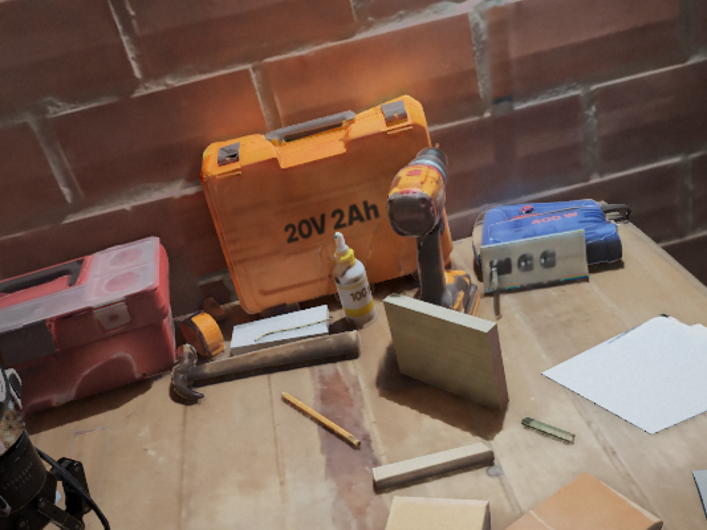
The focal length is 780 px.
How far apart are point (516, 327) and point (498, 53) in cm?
39.7

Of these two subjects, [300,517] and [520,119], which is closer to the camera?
[300,517]

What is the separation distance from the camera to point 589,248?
3.487 ft

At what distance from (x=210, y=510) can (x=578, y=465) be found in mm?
394

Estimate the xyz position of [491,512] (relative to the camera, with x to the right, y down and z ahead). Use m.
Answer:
(0.133, 0.238, 0.744)

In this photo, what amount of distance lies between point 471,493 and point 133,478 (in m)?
0.404

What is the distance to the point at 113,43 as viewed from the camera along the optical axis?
3.360 feet

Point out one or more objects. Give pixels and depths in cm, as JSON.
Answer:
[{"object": "orange cordless drill", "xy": [419, 186], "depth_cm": 90.2}, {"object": "small wooden strip", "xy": [421, 469], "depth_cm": 81.0}, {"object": "white sheets", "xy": [681, 361], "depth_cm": 87.7}, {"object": "blue jigsaw", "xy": [517, 260], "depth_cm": 106.4}]

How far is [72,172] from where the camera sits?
1.099 meters

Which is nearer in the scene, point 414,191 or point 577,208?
point 414,191

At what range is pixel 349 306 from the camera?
1079 mm

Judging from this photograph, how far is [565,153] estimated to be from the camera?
47.21 inches

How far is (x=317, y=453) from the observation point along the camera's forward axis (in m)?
0.887

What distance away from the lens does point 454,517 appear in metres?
0.730

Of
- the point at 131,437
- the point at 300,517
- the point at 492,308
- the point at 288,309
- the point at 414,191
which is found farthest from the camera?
the point at 288,309

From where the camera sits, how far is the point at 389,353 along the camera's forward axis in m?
1.022

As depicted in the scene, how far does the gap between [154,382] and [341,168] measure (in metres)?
0.394

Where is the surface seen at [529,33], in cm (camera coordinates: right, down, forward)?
(25.1, -32.9, 110.0)
